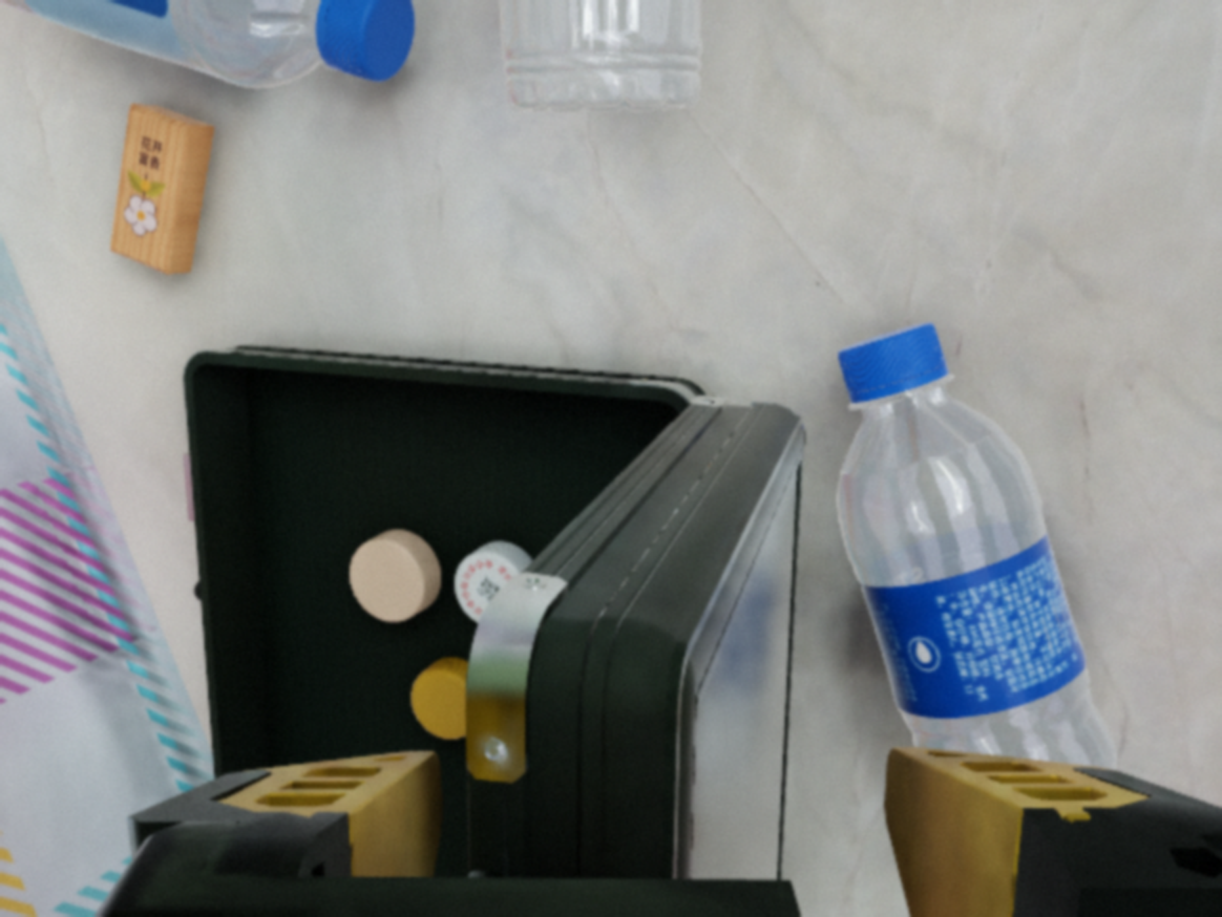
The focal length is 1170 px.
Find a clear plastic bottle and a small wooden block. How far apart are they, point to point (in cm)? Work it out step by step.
Clear plastic bottle: pixel (953, 669), depth: about 33.7 cm
Small wooden block: pixel (170, 230), depth: about 45.7 cm
Gap in the image plane: about 31.0 cm
Depth gap = 45.7 - 33.7 = 12.0 cm
Total distance = sqrt(gap in the image plane^2 + depth gap^2) = sqrt(31.0^2 + 12.0^2) = 33.2 cm
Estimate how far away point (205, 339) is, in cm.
48.2
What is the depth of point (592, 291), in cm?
41.4
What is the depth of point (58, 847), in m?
0.50
